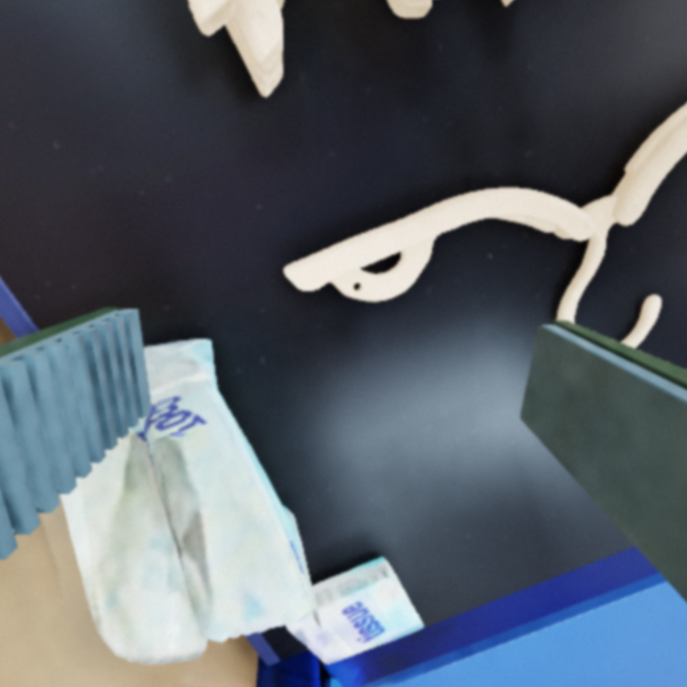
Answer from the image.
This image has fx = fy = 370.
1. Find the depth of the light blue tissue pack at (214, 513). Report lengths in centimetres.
Depth: 13.5 cm.
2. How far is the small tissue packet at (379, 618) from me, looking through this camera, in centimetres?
It's roughly 20.4 cm from the lens.
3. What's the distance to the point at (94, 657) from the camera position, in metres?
The point at (94, 657) sits about 0.143 m away.
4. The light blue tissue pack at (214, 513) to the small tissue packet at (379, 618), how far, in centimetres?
It comes to 13.0 cm.
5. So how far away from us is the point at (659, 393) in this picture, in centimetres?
About 5.0 cm from the camera.
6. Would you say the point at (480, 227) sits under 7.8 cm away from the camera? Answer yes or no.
No
